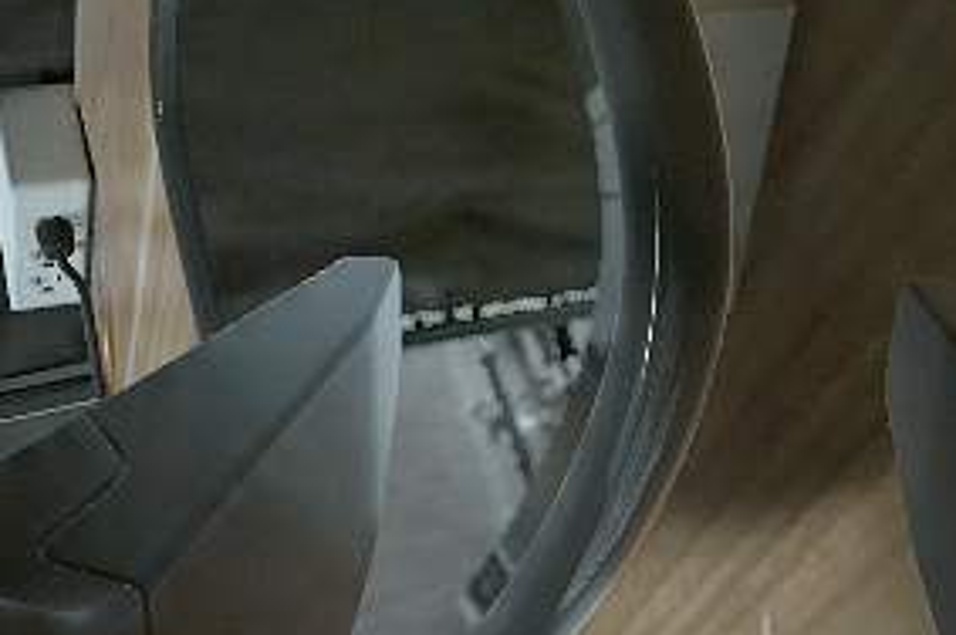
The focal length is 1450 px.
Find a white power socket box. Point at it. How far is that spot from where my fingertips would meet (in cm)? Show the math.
Where the fingertips would meet: at (644, 334), depth ≈ 11.2 cm
White power socket box: at (32, 207), depth ≈ 81.8 cm
Ahead = object depth - fingertip depth = 81.8 - 11.2 = 70.6 cm
Right of the fingertips ≈ -30.9 cm
Down from the fingertips ≈ 0.4 cm
Total distance = √(ahead² + right² + down²) = √(70.6² + (-30.9)² + 0.4²) = 77.1 cm
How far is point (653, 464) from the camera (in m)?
0.12
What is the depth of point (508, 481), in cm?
14.8
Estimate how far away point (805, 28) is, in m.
0.19
